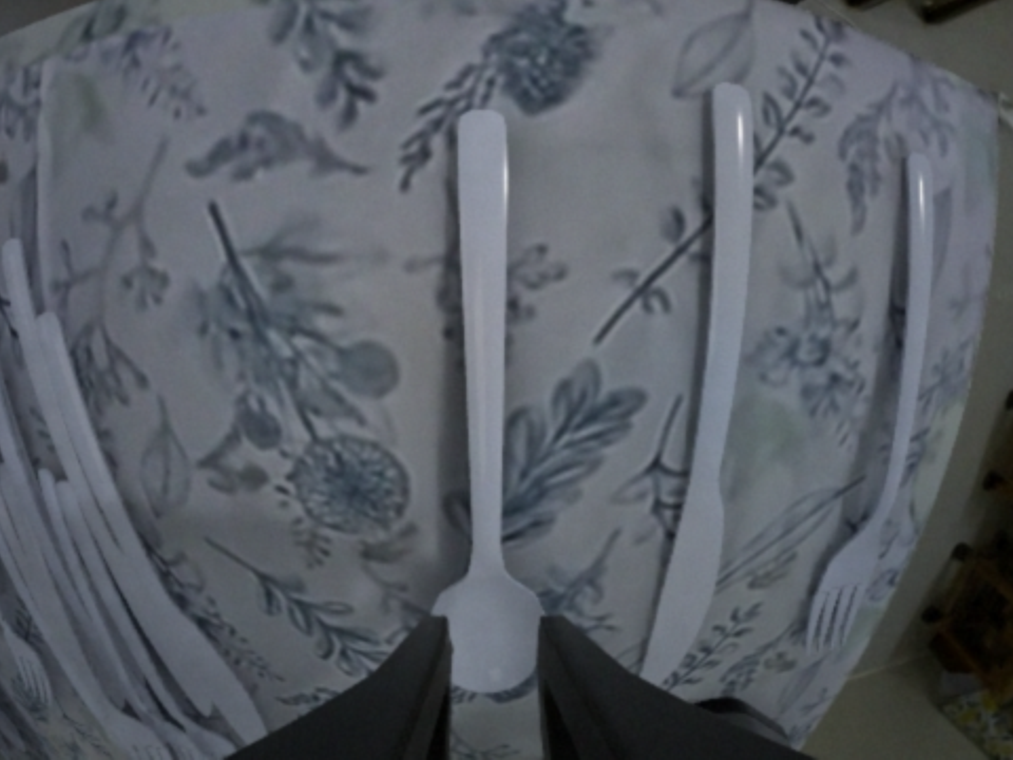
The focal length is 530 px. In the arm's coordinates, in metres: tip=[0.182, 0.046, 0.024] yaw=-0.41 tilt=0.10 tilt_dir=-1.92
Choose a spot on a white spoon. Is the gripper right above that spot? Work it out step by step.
White spoon: at (497, 600)
Spot straight below the gripper: (491, 572)
Offset right in the image ≈ 0.002 m
Offset up in the image ≈ -0.014 m
Image right, in the arm's axes = (cos(yaw), sin(yaw)) = (cos(-0.41), sin(-0.41)) = (0.917, -0.399)
Image up, in the arm's axes = (-sin(yaw), cos(yaw)) = (0.399, 0.917)
Move = offset right * image right + offset up * image up = 0.002 * (0.917, -0.399) + (-0.014) * (0.399, 0.917) = (-0.004, -0.014) m
New position = tip + move = (0.182, 0.046) + (-0.004, -0.014) = (0.178, 0.032) m
Distance to move = sqrt((-0.004)^2 + (-0.014)^2) = 0.015 m
Lined up (within 0.02 m)? 0.015 < 0.02, so yes
